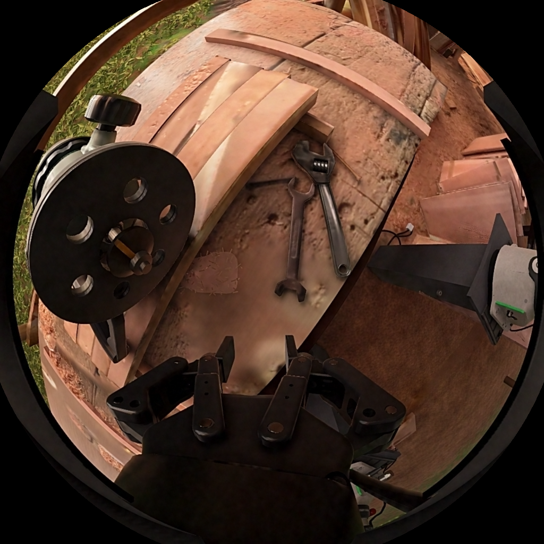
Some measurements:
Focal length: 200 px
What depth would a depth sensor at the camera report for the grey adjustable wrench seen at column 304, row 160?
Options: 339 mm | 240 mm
240 mm
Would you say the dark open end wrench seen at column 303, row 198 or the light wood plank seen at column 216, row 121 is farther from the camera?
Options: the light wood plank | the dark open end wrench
the dark open end wrench
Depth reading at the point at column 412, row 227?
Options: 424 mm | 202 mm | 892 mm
892 mm
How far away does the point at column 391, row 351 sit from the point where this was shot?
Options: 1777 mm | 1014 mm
1014 mm
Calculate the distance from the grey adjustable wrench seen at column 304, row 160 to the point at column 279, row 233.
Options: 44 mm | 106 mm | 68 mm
106 mm
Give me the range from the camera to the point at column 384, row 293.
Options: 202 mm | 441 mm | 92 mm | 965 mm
965 mm
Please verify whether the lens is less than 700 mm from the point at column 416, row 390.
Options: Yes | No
No
